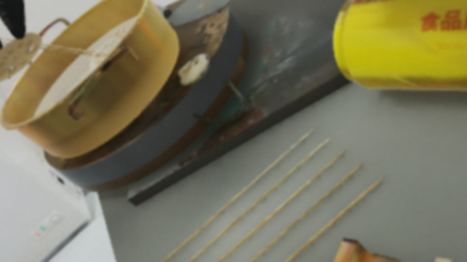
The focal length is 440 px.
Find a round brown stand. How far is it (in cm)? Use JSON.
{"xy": [202, 99], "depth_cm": 60.7}
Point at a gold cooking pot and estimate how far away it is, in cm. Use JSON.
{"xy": [144, 54], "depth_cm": 61.0}
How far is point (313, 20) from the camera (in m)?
0.635
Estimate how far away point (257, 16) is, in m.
0.745
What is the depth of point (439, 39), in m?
0.371
